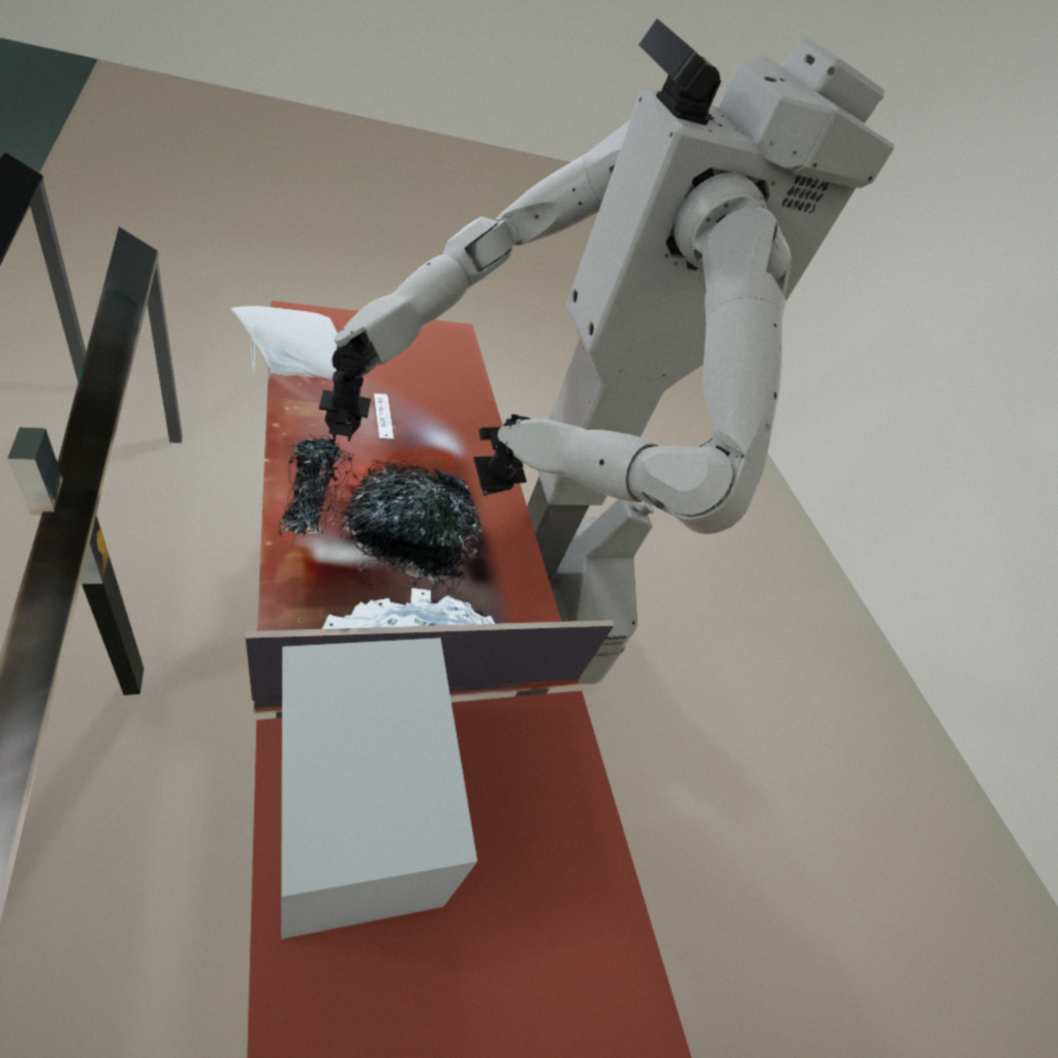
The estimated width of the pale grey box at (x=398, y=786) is 0.2 m.
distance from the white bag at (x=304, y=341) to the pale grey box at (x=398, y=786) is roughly 1.3 m
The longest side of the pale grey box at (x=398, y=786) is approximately 0.4 m.
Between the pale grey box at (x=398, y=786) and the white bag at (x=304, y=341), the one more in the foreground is the pale grey box.
